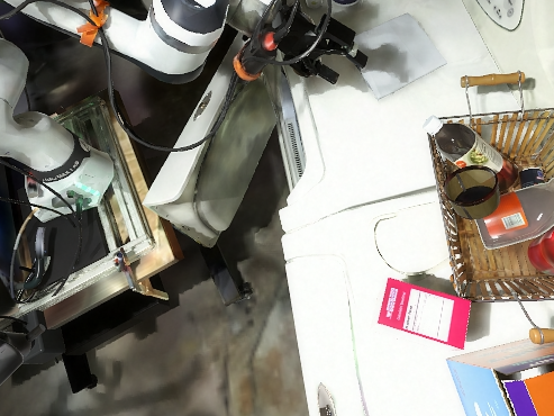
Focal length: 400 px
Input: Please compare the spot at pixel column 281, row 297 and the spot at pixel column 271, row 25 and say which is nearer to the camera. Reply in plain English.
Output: The spot at pixel column 271, row 25 is nearer.
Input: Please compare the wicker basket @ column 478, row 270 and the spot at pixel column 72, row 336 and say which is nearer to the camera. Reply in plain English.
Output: The wicker basket @ column 478, row 270 is nearer.
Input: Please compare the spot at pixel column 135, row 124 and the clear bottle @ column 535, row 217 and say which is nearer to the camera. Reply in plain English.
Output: The clear bottle @ column 535, row 217 is nearer.
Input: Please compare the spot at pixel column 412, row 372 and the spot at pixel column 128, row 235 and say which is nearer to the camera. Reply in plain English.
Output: The spot at pixel column 412, row 372 is nearer.
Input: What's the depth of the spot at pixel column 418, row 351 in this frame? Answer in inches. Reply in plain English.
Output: About 26.3 inches from the camera.
